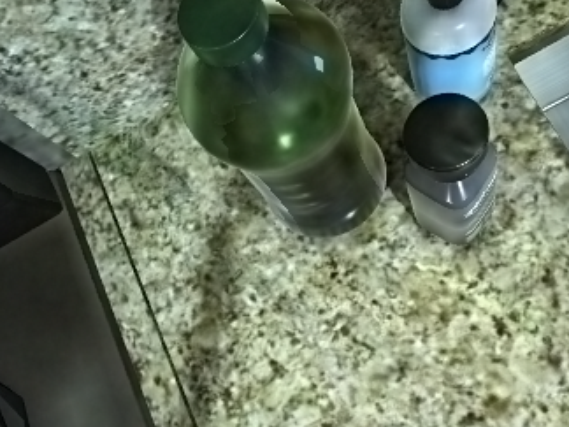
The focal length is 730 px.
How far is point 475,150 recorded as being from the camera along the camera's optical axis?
44.2cm

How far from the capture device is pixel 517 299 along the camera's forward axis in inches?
22.75

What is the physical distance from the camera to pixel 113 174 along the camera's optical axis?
0.70 metres

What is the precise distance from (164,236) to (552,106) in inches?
16.44

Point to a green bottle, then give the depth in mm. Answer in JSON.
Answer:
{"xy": [283, 122], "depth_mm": 421}

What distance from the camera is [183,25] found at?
386 millimetres

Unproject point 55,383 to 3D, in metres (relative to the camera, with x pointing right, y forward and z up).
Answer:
(-0.208, 0.644, -0.154)

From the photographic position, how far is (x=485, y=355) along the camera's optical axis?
0.57m

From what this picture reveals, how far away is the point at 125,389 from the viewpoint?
24.63 inches

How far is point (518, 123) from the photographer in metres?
0.62

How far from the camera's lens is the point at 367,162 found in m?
0.56

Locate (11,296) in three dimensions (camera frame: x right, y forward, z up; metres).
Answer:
(-0.262, 0.681, -0.079)
